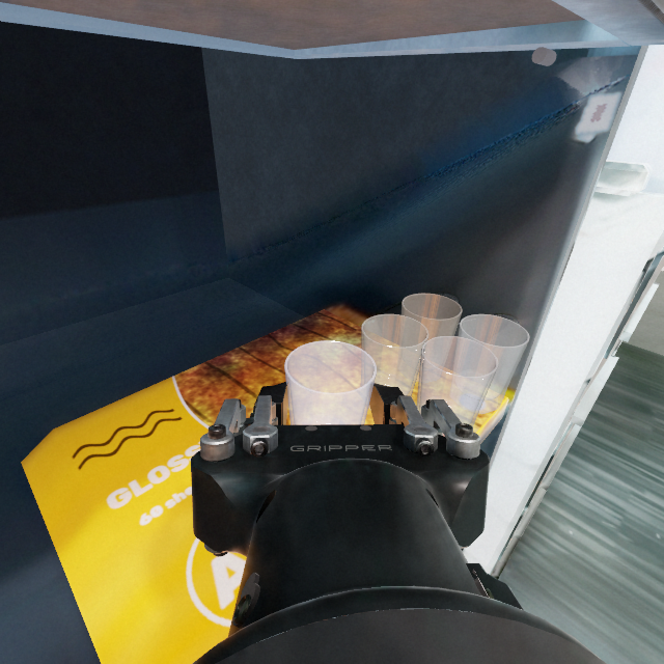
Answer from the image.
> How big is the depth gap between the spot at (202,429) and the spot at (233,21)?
6.6 centimeters
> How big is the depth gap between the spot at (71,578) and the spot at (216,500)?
10.3 centimeters
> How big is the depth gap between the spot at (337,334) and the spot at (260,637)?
37.3 centimeters
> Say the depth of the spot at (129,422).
28.9 centimeters
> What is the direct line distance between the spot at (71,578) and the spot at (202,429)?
11.1 centimeters
